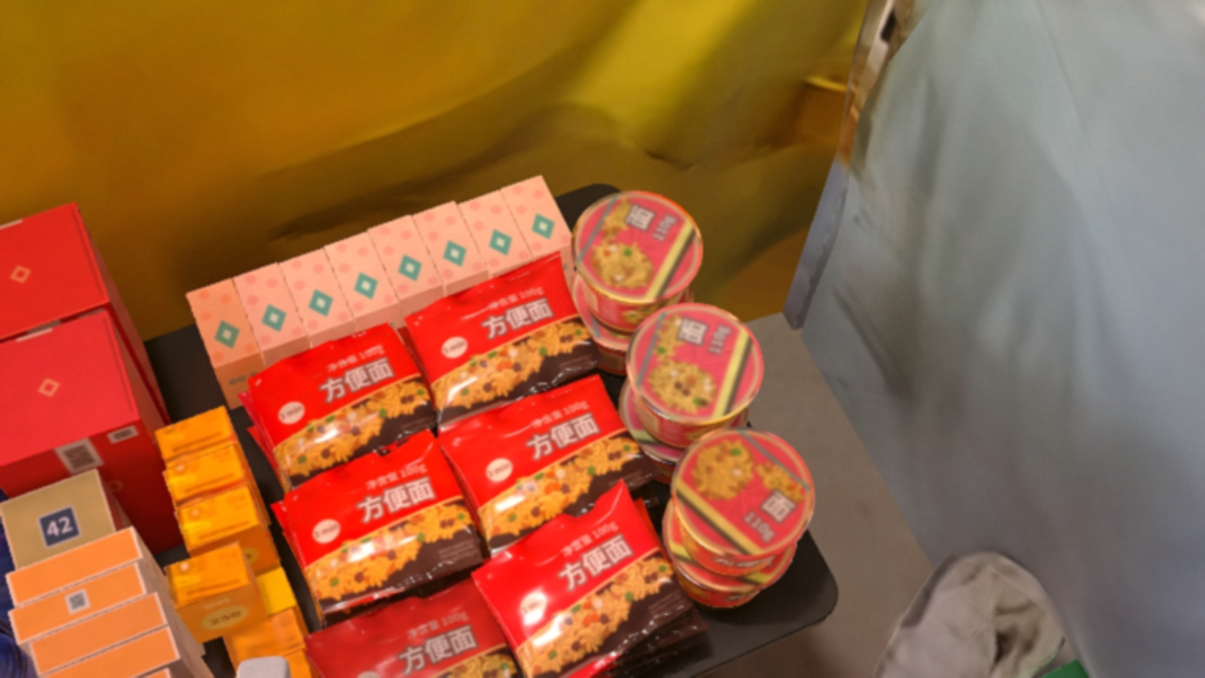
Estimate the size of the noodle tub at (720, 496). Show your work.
True size ≈ 14.4 cm
Edges: (726, 427), (761, 569)
Apparent size = √((761 - 726)² + (569 - 427)²) = 146 px
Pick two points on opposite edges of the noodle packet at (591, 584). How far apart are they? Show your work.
True size ≈ 17.2 cm
Edges: (505, 634), (658, 547)
Apparent size = √((658 - 505)² + (634 - 547)²) = 176 px
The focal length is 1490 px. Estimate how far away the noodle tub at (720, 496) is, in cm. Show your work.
Depth = focal length × true size / apparent size = 1490 × 14.4 / 146 = 147.0 cm
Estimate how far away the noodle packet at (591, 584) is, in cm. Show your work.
Depth = focal length × true size / apparent size = 1490 × 17.2 / 176 = 145.6 cm
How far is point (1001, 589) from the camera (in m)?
2.213
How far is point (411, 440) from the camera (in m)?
1.523
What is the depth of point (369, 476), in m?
1.488
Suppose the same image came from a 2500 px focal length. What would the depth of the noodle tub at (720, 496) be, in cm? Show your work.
Depth = focal length × true size / apparent size = 2500 × 14.4 / 146 = 246.6 cm
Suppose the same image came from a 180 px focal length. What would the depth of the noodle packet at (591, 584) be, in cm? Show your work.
Depth = focal length × true size / apparent size = 180 × 17.2 / 176 = 17.6 cm
